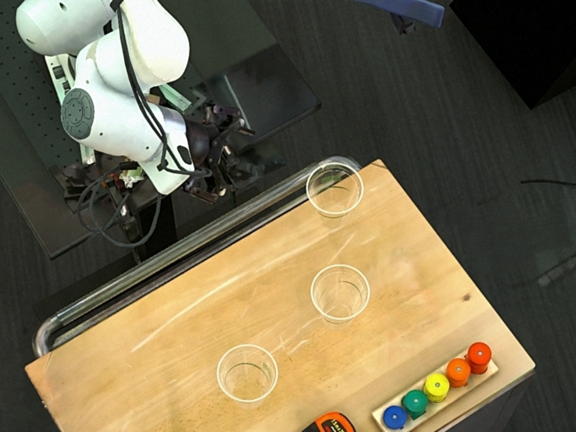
Query: How much distance separates the camera from the clear cup at x=336, y=194? Reply in plain English.
Result: 2.30 m from the camera.
Query: Say which is more distant from the camera: the surface at x=194, y=110 or the surface at x=182, y=44. Reply in plain English.
Result: The surface at x=194, y=110 sits farther back.
Query: The surface at x=294, y=231 is how far from the camera? Reply in plain English.
Result: Around 2.30 m.
Query: Work out how far the surface at x=149, y=417 is from the surface at x=294, y=231. Reply in plain English.
Result: 0.40 m or so.
Query: Checking: how far is the surface at x=368, y=216 from my camera right now? Reply in plain English.
Result: Around 2.31 m.
Query: Are the camera and the surface at x=68, y=29 separated by more than 1 m? Answer yes or no.
Result: Yes
Query: What is the distance between the camera and the surface at x=149, y=417? Reply in plain English.
Result: Close to 2.16 m.
